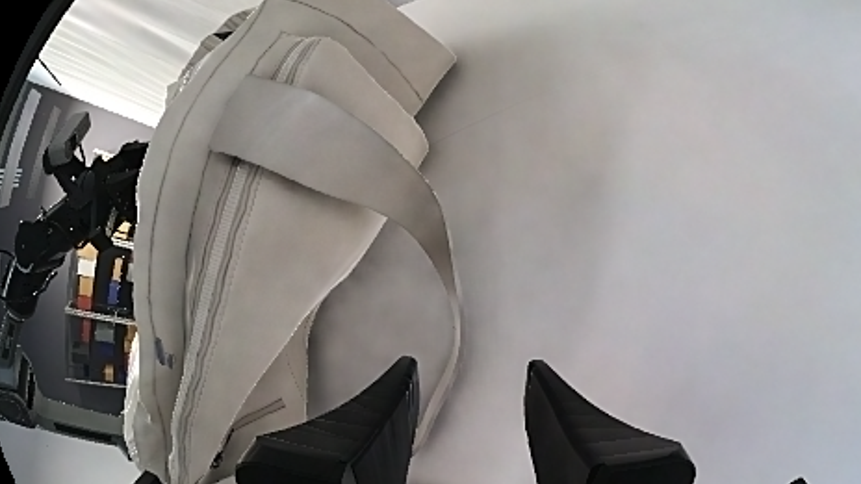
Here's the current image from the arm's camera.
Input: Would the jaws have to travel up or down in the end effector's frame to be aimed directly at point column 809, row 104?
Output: up
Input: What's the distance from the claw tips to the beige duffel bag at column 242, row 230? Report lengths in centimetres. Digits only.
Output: 11.3
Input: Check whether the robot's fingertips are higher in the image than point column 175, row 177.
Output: No
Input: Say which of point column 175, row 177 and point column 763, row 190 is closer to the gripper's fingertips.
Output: point column 175, row 177
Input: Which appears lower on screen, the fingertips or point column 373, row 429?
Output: Point column 373, row 429
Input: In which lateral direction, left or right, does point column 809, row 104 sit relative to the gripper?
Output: right
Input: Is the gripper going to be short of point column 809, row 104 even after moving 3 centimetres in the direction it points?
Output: Yes
